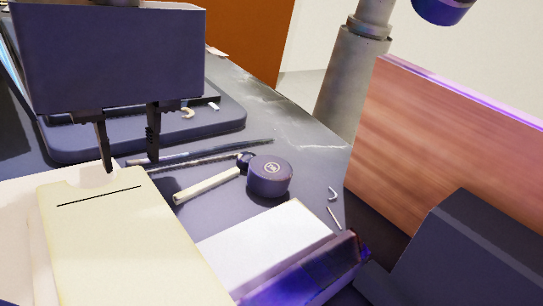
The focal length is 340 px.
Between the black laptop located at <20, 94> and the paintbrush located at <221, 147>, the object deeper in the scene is the paintbrush.
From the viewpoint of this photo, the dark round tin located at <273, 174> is 386 mm away.
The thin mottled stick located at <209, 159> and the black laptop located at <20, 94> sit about 210 mm from each other.
